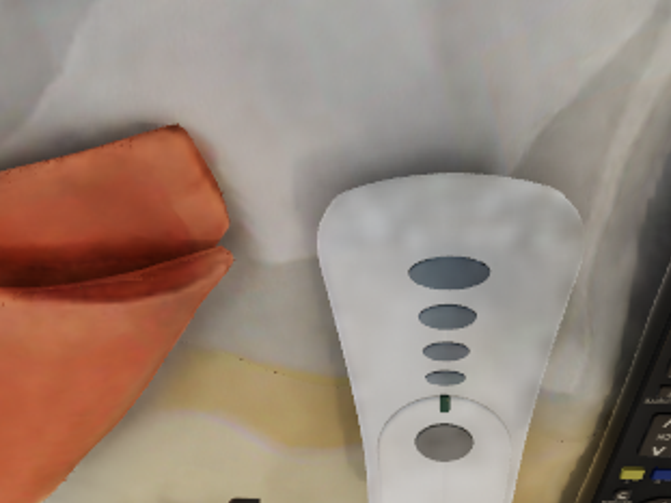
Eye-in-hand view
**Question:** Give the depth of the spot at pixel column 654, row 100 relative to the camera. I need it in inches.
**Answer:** Approx. 7.4 in

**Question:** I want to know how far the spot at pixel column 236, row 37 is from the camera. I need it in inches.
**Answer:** Approx. 6.5 in

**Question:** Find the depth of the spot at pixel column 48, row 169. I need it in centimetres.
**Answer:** Approx. 17.8 cm

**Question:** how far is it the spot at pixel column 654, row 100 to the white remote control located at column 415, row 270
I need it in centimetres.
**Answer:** Approx. 8.1 cm

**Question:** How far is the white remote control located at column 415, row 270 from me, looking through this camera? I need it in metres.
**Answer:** Approx. 0.160 m

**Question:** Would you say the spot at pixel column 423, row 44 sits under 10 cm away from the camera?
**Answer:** No

